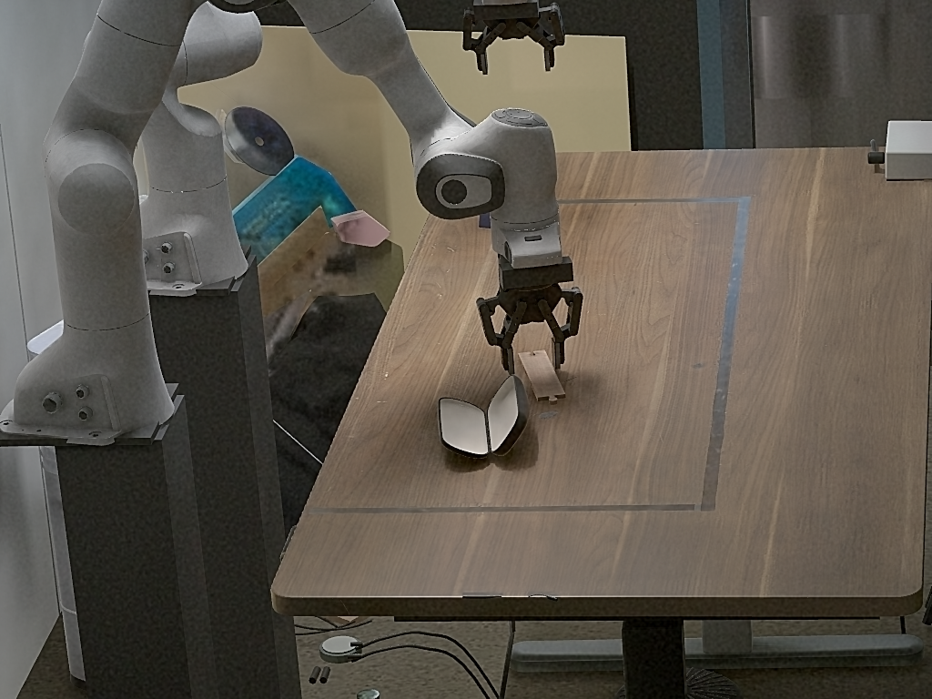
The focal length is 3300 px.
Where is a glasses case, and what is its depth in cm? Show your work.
Location: (460, 428)
Endpoints: (439, 437), (529, 407)
Size in pixels = sqrt((529 - 439)^2 + (437 - 407)^2) = 95 px
Real size: about 11.6 cm
Distance = focal length * real size / size in pixels = 3300 * 11.6 / 95 = 402.9 cm
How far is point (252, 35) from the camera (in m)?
4.555
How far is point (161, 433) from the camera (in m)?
4.181
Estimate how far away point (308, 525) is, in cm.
389.6
